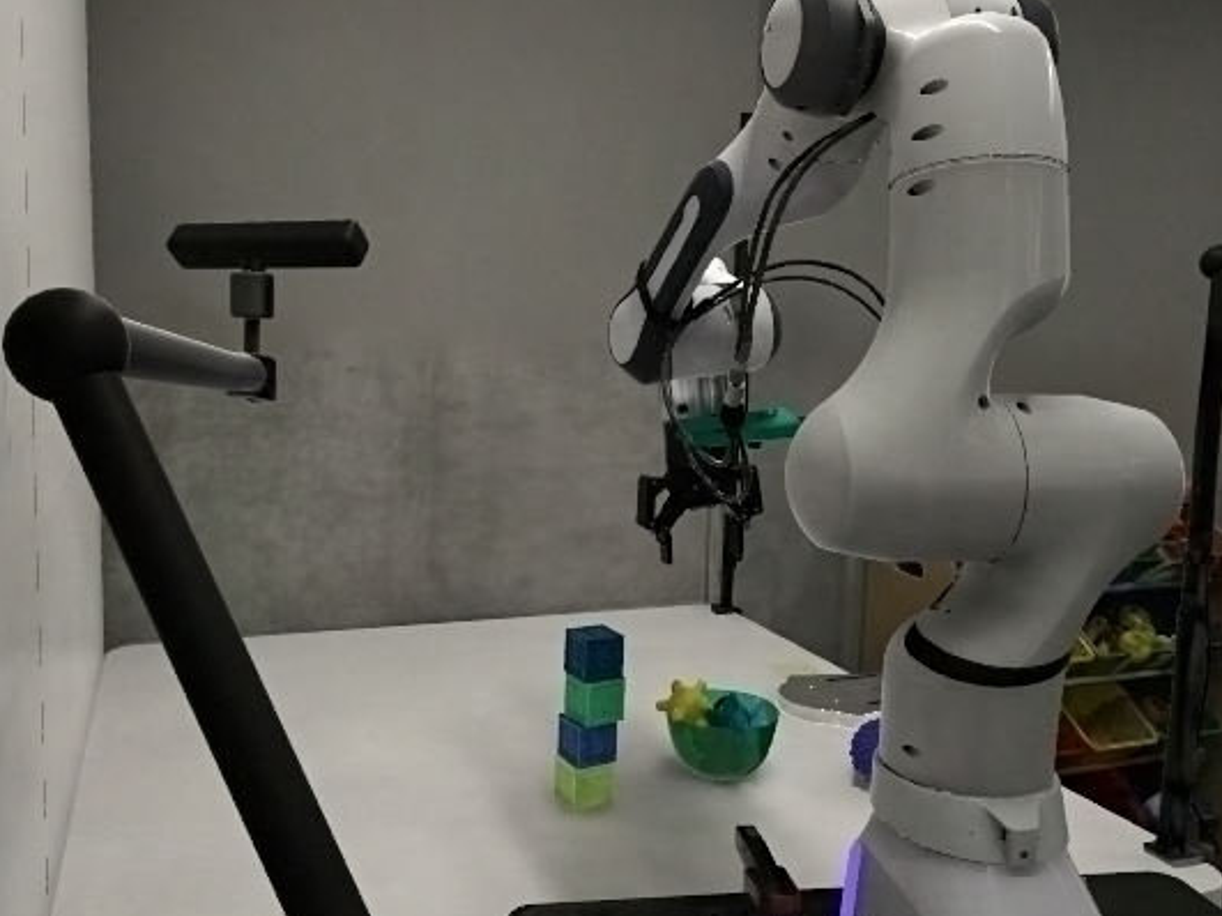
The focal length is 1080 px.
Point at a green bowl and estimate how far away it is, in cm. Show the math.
Pixel: (721, 749)
Edges: (674, 749), (772, 734)
Apparent size = √((772 − 674)² + (749 − 734)²) = 99 px
Real size ≈ 12.8 cm
Depth = focal length × real size ÷ apparent size = 1080 × 12.8 ÷ 99 = 139.6 cm
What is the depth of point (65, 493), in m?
1.29
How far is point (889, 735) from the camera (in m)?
0.72
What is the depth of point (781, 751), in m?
1.51
